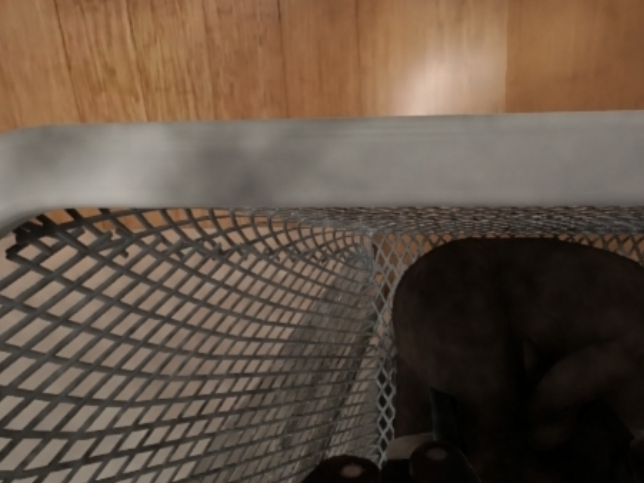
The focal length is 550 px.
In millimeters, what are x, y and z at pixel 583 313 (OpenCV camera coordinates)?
(71, 19, 138)

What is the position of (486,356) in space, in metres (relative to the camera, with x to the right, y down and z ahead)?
(0.045, 0.032, 0.142)

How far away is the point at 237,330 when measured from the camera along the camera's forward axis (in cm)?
55.3

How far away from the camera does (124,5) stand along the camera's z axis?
107.5 cm

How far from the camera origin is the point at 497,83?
0.945m

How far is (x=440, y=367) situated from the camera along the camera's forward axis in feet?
0.481

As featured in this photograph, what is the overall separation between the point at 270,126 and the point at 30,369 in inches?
2.35

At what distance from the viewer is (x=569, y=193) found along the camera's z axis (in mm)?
65

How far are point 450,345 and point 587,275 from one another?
42 millimetres

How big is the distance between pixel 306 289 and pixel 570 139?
2.023 ft

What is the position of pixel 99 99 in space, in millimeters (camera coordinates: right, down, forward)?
(-408, -258, 1127)

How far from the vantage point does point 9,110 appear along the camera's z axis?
1.177m

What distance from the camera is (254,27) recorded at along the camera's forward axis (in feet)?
3.370

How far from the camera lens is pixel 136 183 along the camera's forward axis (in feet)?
0.256

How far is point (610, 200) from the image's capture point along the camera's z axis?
0.209ft
